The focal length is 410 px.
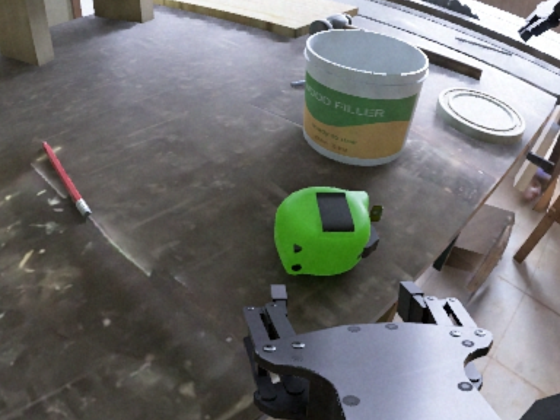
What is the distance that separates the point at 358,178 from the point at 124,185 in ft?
0.639

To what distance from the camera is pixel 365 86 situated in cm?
30.3

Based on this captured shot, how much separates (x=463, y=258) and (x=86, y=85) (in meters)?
1.338

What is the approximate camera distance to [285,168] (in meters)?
0.349

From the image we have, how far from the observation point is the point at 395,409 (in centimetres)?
10.2

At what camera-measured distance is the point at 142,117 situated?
402mm

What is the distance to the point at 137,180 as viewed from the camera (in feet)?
1.076

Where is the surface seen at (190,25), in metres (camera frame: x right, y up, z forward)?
(-0.148, 0.306, 0.628)

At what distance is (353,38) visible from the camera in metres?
0.377

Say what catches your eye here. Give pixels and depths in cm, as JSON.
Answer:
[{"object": "green tape measure", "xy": [334, 222], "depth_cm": 25.2}, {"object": "white round plastic tub", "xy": [343, 94], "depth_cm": 31.5}]

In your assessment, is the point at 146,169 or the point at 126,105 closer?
the point at 146,169

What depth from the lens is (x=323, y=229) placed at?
9.77 inches

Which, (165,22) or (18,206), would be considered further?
(165,22)

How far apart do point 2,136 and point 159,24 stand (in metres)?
0.371

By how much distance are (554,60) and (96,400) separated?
0.832 m

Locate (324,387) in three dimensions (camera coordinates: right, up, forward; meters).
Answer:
(0.014, -0.055, 0.119)

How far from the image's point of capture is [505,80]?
539 mm
